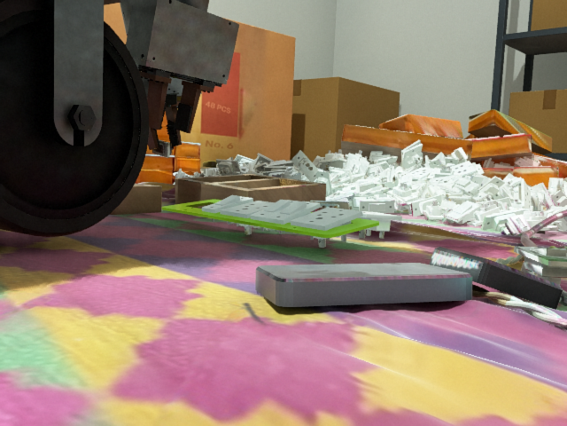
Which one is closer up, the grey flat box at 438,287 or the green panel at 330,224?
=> The grey flat box.
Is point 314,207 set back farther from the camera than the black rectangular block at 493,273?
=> Yes.
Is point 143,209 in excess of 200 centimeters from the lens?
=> No.
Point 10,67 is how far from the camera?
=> 39.3 centimeters.
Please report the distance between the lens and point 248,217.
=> 54.3 centimeters.
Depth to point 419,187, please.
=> 94.5 centimeters.
